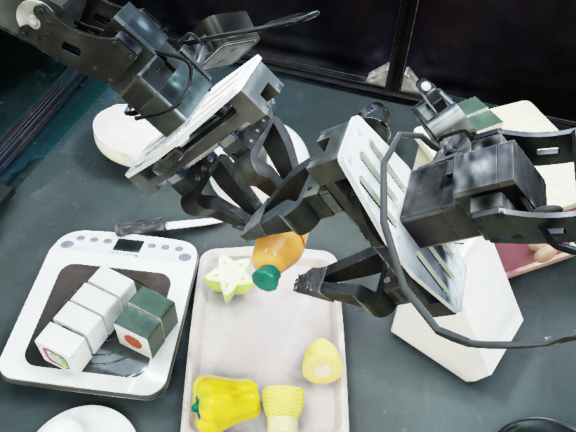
The camera sees the sushi slice at (146, 339) at a depth of 542 mm.
Of the spot at (314, 8) and the spot at (466, 332), the one with the larger depth is the spot at (314, 8).
The real-world distance between the yellow toy food at (316, 367) and the sushi slice at (146, 339) is approximately 156 mm.
The yellow toy food at (316, 367) is at a depth of 577 mm.
Measured from the camera, the closer of the spot at (359, 335) and the spot at (255, 162) is the spot at (255, 162).
